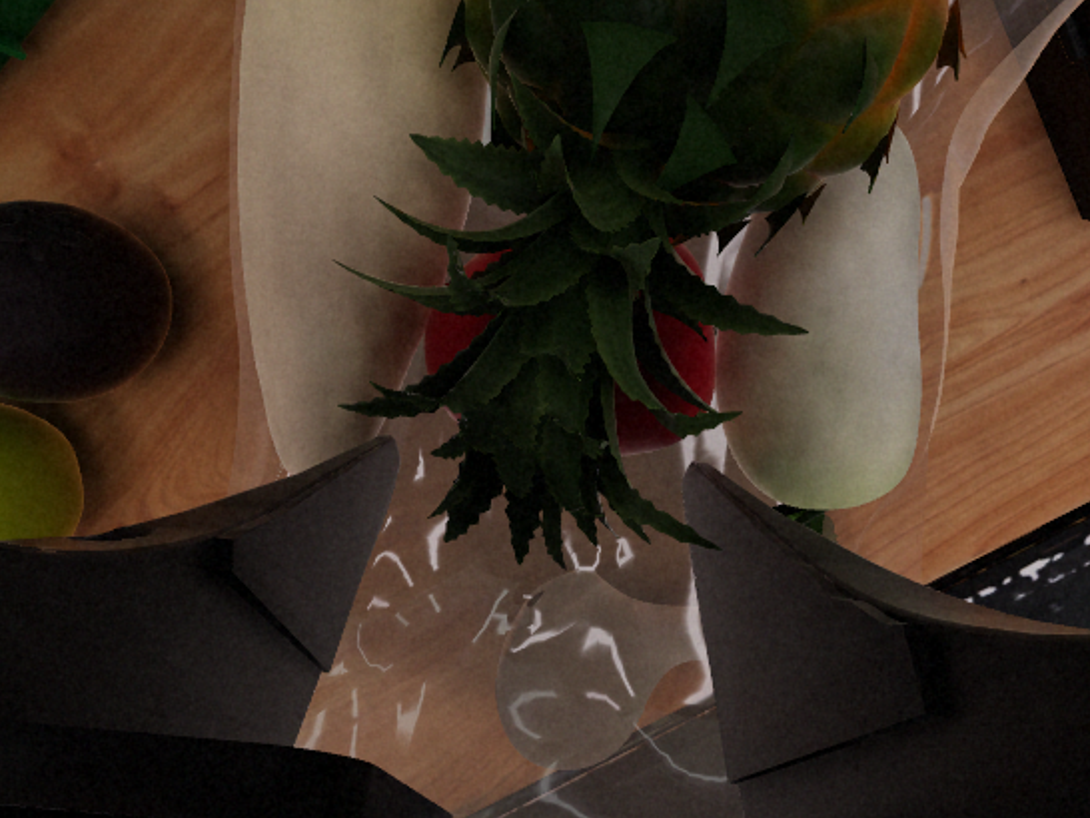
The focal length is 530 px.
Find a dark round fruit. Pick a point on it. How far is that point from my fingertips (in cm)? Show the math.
Where the fingertips would meet: at (543, 443), depth ≈ 14.2 cm
Dark round fruit: at (4, 294), depth ≈ 13.4 cm
Forward = object depth - fingertip depth = 13.4 - 14.2 = -0.8 cm
Right of the fingertips ≈ -13.8 cm
Down from the fingertips ≈ -3.9 cm
Total distance = sqrt(forward^2 + right^2 + down^2) = sqrt((-0.8)^2 + (-13.8)^2 + (-3.9)^2) = 14.4 cm
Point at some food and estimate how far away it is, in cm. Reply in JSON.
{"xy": [679, 64], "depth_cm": 8.4}
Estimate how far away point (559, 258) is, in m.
0.09
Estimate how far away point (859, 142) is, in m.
0.10
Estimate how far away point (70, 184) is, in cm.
18.4
